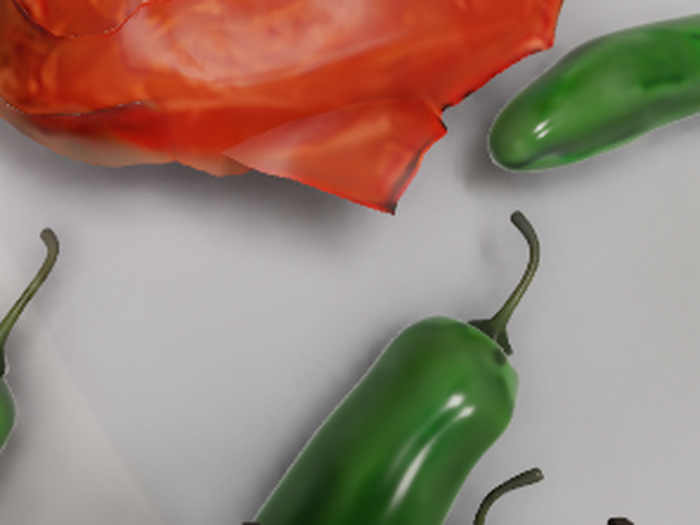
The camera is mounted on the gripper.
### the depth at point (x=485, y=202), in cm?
21.4

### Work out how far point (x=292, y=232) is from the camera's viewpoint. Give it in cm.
19.8

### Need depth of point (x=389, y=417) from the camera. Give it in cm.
16.5

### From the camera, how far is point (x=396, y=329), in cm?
20.4

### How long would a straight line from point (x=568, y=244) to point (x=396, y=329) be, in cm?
6.8

